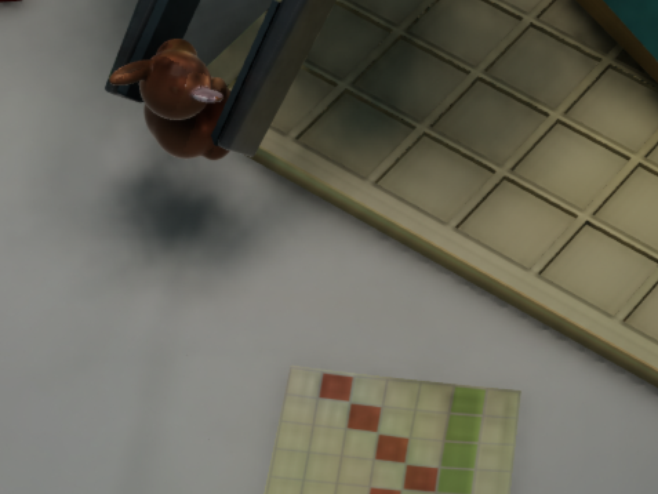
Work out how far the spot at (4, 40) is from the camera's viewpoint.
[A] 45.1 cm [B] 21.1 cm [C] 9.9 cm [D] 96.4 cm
D
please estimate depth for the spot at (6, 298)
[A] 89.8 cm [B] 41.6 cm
A
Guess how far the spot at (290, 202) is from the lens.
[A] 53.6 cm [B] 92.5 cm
B
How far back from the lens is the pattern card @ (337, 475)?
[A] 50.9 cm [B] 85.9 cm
B
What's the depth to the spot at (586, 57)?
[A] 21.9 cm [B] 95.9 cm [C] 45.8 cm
B
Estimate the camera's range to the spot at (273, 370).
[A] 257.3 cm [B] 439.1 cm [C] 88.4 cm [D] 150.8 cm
C
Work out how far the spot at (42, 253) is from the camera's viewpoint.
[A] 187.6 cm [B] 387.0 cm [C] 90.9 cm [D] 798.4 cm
C
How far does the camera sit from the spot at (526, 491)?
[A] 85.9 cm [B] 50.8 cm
A
